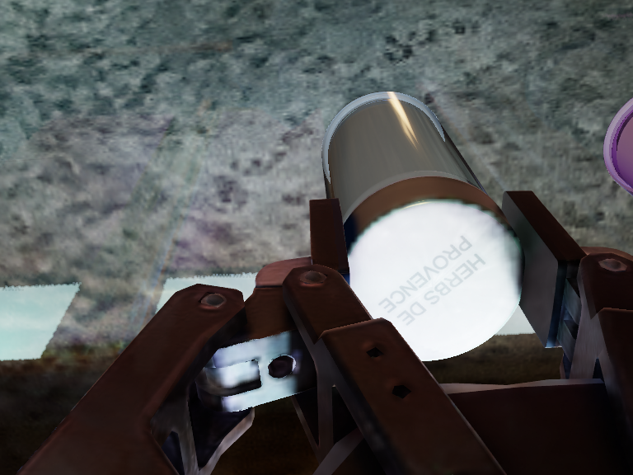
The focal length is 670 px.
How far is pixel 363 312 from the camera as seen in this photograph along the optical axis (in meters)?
0.113

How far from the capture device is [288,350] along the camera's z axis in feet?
0.400

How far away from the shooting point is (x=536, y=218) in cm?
15.0

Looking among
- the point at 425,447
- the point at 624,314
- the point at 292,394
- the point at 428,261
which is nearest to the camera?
the point at 425,447

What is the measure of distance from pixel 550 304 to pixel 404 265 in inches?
1.26

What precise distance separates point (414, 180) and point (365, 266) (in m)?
0.023

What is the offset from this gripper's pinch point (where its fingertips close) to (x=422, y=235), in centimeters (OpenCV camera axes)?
(-0.2, 0.2, -2.4)

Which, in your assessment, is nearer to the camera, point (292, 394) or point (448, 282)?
point (292, 394)

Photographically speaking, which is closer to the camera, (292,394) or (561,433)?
(561,433)

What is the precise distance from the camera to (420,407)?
0.085 metres

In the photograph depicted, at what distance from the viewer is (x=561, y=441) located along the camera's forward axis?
0.089m

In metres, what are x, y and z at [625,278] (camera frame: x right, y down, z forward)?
(0.056, 0.007, 0.121)

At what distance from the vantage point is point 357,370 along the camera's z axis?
0.303 ft

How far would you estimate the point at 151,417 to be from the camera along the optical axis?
0.303 ft

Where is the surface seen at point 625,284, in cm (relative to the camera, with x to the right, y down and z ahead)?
(5.5, 0.8, 11.9)

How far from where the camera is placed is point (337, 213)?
6.11 inches

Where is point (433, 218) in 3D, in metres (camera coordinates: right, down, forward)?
(0.026, -0.004, 0.145)

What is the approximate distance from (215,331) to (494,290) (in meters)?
0.073

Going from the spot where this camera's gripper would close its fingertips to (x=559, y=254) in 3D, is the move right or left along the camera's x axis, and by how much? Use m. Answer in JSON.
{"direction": "right", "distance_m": 0.024}

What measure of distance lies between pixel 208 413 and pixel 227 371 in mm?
11

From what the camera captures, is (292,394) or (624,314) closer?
(624,314)

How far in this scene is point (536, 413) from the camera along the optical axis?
0.310 feet

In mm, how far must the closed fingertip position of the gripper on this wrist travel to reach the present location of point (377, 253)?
26

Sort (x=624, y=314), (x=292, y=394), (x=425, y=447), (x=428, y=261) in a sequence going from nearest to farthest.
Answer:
(x=425, y=447)
(x=624, y=314)
(x=292, y=394)
(x=428, y=261)
